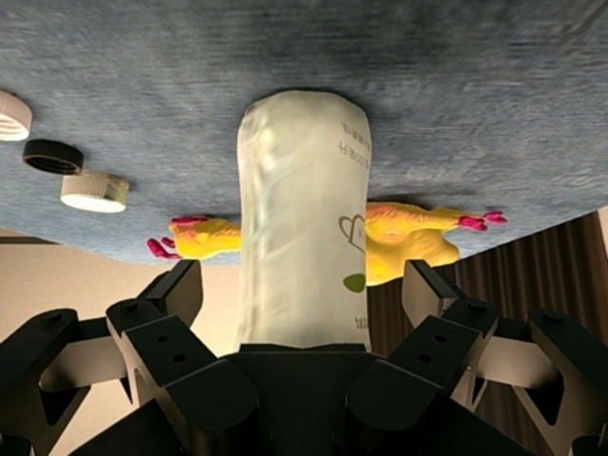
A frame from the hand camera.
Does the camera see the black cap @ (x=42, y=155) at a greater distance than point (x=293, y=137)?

Yes.

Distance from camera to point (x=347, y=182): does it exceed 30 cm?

No.

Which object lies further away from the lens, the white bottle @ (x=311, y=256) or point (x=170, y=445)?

I'd go with the white bottle @ (x=311, y=256).

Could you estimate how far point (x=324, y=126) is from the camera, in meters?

It's about 0.141 m away.

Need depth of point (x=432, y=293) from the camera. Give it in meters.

About 0.113 m from the camera.

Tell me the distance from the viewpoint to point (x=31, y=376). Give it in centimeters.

About 7.7 cm.

